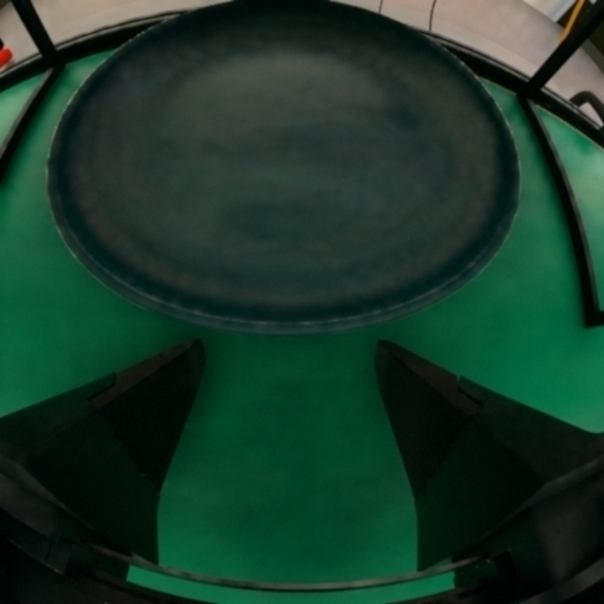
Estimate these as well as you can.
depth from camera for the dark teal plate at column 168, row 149 around 10.7 cm
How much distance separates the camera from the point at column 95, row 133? around 9.7 cm
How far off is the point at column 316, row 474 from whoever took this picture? around 10.7 cm
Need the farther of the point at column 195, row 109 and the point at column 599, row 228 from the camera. the point at column 599, row 228
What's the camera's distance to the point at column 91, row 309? around 10.9 cm
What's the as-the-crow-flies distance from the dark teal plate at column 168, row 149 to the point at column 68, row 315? around 8.7 cm
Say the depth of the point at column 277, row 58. around 12.7 cm
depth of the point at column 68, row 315 around 10.8 cm
